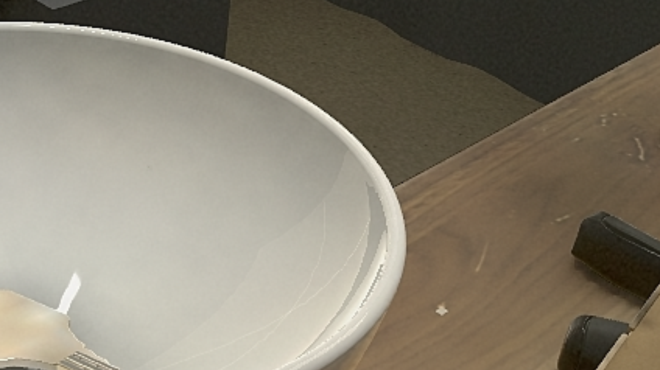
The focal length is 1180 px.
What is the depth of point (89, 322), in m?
0.276
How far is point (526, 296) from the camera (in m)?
0.468
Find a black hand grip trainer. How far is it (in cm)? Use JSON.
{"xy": [646, 269], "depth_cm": 46.1}
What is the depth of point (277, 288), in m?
0.261
